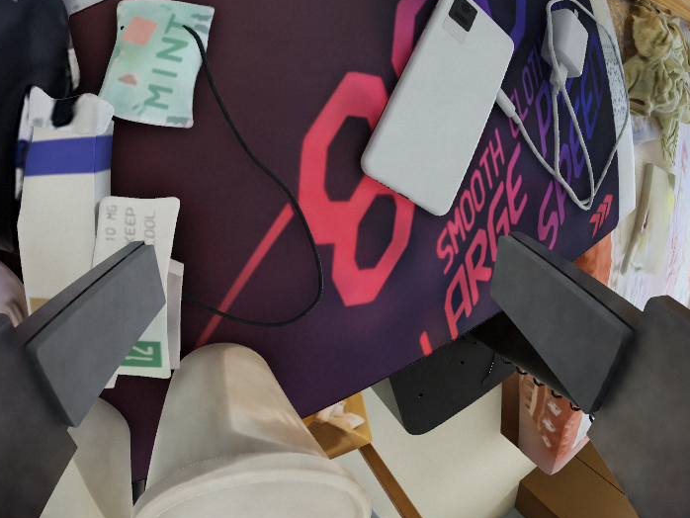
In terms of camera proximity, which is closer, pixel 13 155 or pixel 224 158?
pixel 13 155

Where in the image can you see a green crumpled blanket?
[647,74]

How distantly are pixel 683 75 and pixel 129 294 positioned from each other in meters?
1.228

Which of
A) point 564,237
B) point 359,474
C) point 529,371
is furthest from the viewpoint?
point 359,474

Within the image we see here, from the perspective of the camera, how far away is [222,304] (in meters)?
0.194

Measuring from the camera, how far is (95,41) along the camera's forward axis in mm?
127

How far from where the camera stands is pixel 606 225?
341 millimetres

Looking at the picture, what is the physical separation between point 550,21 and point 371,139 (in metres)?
0.210

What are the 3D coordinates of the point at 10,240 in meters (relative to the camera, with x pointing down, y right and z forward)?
(-0.009, -0.157, 0.112)

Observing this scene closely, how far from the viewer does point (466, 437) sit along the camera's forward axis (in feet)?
5.265

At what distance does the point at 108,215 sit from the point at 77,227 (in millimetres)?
17

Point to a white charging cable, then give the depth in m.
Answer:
(551, 170), 0.268 m

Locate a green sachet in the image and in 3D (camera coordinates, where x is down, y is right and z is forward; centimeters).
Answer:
[134, 90], at (-8.1, -10.0, 13.4)

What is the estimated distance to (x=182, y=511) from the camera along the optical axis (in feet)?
0.293

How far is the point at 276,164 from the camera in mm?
186

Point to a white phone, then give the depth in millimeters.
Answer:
(464, 59), 202 millimeters

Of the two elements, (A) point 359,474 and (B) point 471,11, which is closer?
(B) point 471,11

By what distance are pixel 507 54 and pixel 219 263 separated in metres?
0.249

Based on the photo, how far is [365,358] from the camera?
244mm

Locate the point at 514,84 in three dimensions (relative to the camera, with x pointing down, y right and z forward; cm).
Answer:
(-13.9, 13.6, 23.5)

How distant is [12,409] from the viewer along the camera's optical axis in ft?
0.105
